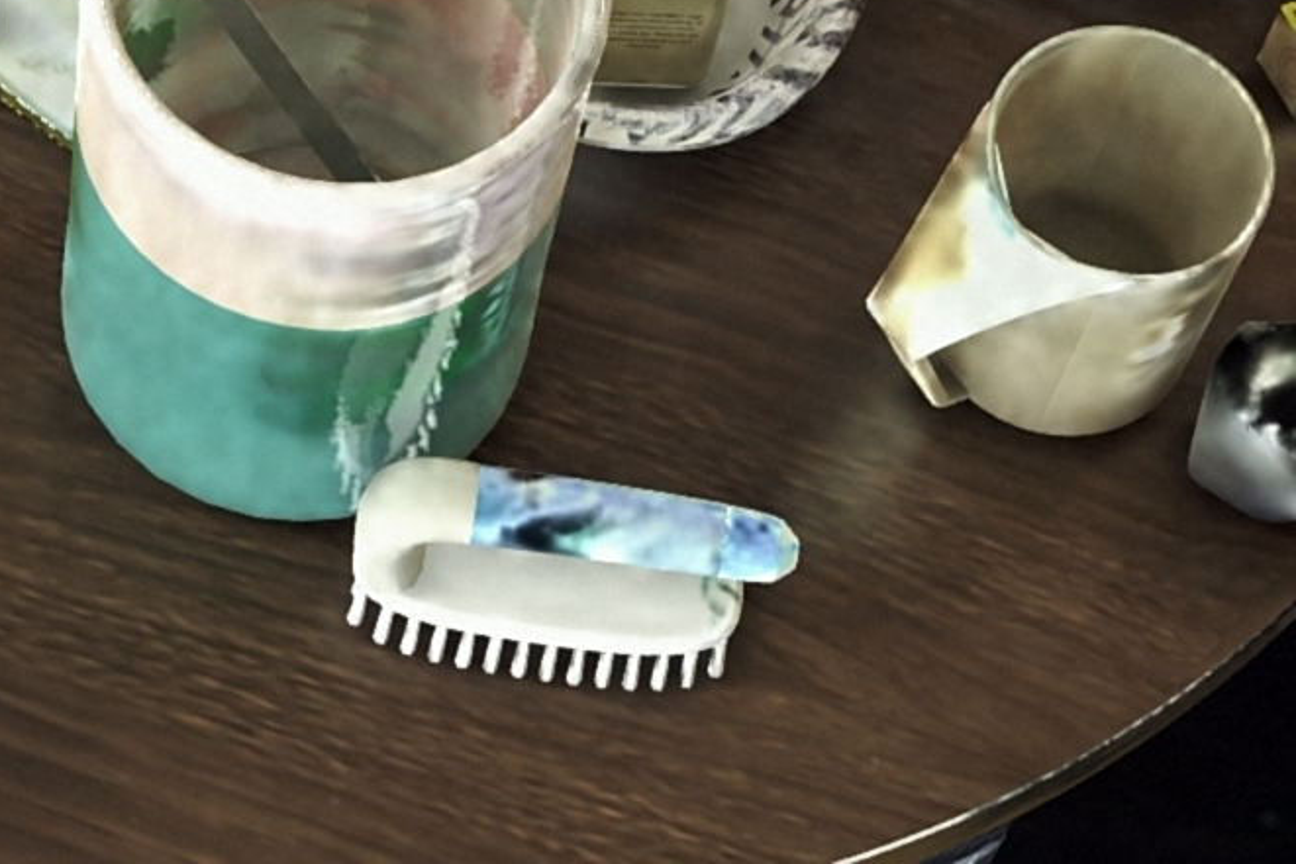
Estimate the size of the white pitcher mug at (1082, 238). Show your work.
Actual size ≈ 12.1 cm
Endpoints: (981, 407), (1198, 49)
Size in pixels = √((1198 - 981)² + (407 - 49)²) = 419 px
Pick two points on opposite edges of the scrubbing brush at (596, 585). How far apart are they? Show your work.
Actual size ≈ 10.8 cm
Endpoints: (355, 547), (740, 608)
Size in pixels = √((740 - 355)² + (608 - 547)²) = 390 px
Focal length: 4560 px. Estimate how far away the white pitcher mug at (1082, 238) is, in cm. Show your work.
Depth = focal length · actual size / size in pixels = 4560 · 12.1 / 419 = 131.7 cm
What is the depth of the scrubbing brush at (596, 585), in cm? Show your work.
Depth = focal length · actual size / size in pixels = 4560 · 10.8 / 390 = 126.3 cm
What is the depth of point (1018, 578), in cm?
127.5
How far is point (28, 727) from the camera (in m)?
1.223
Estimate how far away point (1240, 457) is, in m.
1.263
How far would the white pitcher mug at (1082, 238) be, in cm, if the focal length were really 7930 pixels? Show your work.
Depth = focal length · actual size / size in pixels = 7930 · 12.1 / 419 = 229.0 cm
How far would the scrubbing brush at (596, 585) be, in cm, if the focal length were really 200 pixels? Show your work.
Depth = focal length · actual size / size in pixels = 200 · 10.8 / 390 = 5.5 cm
